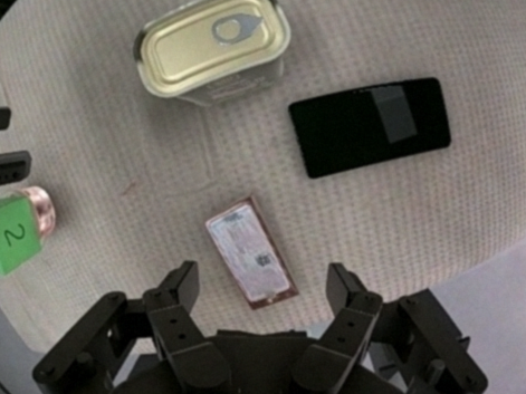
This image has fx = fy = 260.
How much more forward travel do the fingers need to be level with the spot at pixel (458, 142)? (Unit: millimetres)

103mm

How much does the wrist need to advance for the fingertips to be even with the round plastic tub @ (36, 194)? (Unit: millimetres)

109mm

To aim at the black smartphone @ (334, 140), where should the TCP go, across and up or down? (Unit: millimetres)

right: 64mm, up: 85mm

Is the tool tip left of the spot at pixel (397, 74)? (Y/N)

Y

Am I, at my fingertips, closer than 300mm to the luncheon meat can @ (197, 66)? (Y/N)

Y

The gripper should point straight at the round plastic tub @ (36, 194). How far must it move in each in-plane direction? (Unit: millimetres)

left: 288mm, up: 40mm

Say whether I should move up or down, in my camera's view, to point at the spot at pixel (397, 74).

up

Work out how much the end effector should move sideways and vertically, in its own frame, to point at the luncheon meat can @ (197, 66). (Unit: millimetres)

left: 42mm, up: 127mm

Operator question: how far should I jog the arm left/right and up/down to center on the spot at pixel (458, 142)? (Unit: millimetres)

right: 213mm, up: 101mm

